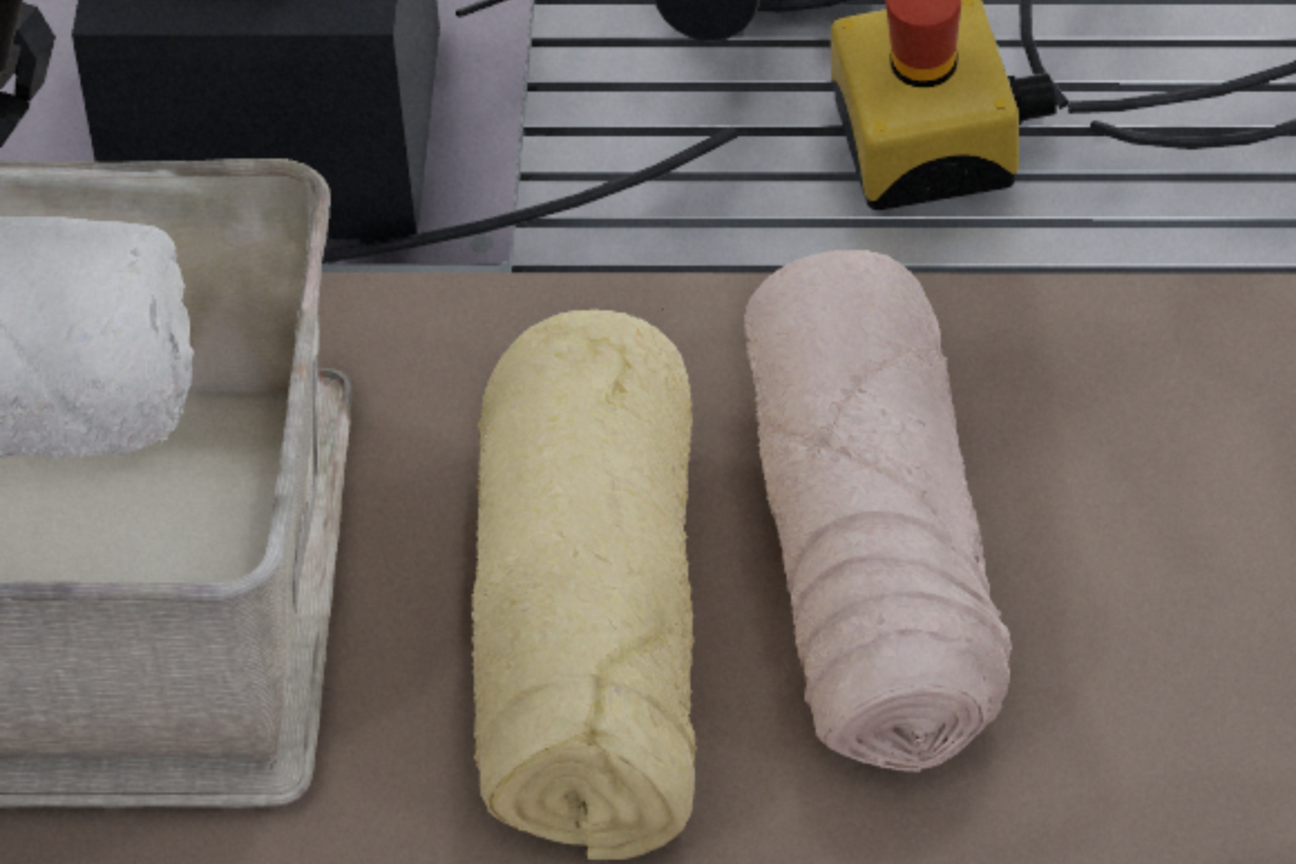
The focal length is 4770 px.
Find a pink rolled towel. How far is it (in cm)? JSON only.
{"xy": [888, 420], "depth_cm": 180.7}
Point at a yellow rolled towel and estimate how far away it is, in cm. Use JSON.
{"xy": [613, 704], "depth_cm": 171.8}
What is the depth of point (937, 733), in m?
1.765
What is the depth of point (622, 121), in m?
2.233
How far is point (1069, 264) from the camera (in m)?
2.167
